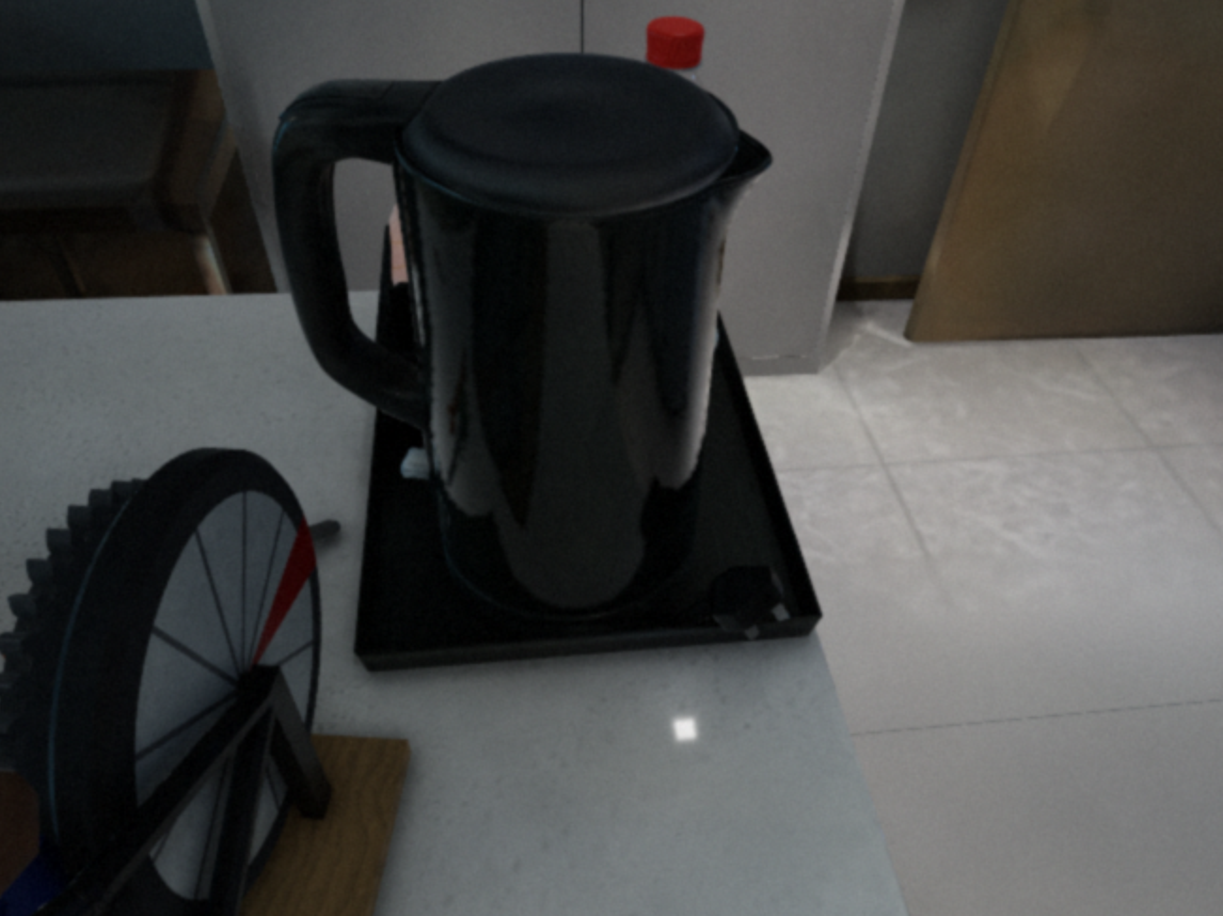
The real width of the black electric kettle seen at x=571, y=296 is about 19 cm.
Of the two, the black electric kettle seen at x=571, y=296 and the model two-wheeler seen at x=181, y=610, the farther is the black electric kettle.
